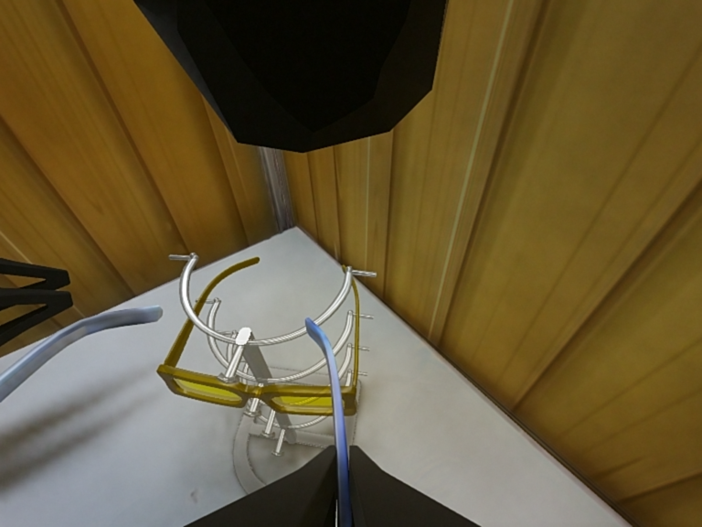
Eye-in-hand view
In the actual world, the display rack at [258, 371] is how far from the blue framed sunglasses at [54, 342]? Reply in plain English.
Just about 117 mm.
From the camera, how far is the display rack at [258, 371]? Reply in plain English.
Depth: 221 mm.
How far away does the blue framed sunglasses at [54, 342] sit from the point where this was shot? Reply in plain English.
It's roughly 129 mm from the lens.
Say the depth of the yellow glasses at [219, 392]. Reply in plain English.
Around 232 mm.
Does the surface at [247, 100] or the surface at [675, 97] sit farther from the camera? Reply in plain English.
Looks like the surface at [675, 97].
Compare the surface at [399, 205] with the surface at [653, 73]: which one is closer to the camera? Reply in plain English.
The surface at [653, 73] is closest.
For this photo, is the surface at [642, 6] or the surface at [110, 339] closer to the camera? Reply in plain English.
The surface at [642, 6] is nearer.
